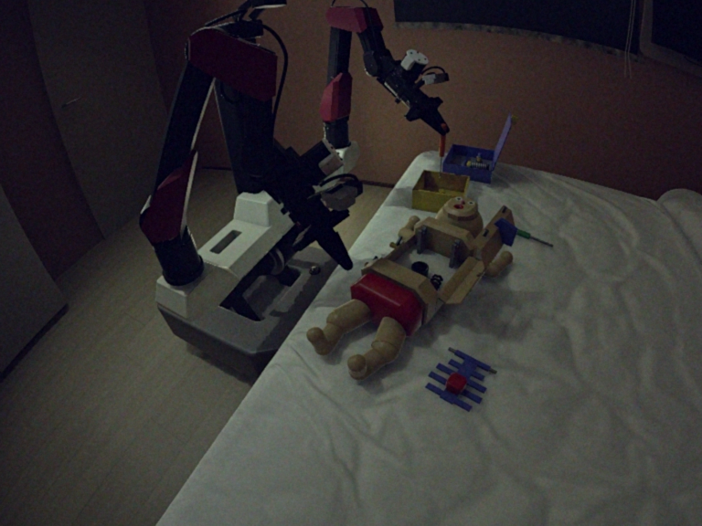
camera range to the surface at [356, 85]: 1843 millimetres
closer to viewer the surface at [276, 231] vs the manikin at [395, 304]: The manikin at [395, 304]
farther of the ribs at [467, 366] and the surface at [131, 411]: The surface at [131, 411]
camera range to the surface at [679, 89]: 996 millimetres
the surface at [359, 317] camera range: 531 millimetres
more distant of the surface at [77, 418] / the surface at [111, 295]: The surface at [111, 295]
